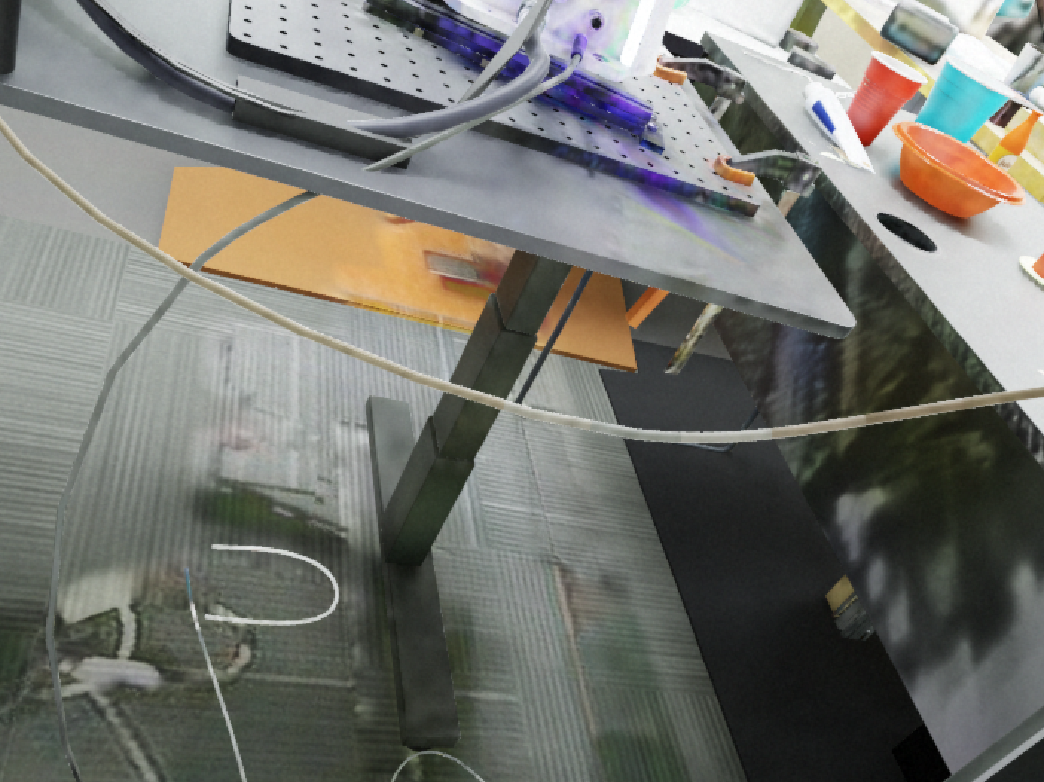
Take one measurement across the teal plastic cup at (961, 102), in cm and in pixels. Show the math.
Real span ≈ 8.3 cm
Edge pixels: (932, 88), (991, 117)
Span in pixels = √((991 − 932)² + (117 − 88)²) = 66 px
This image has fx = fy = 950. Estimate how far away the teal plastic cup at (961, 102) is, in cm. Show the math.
Depth = focal length × real span / span in pixels = 950 × 8.3 / 66 = 119.5 cm
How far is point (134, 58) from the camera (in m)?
0.582
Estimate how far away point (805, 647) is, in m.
1.594
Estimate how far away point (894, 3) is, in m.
2.163
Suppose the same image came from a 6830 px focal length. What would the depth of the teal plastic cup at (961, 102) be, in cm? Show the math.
Depth = focal length × real span / span in pixels = 6830 × 8.3 / 66 = 858.9 cm
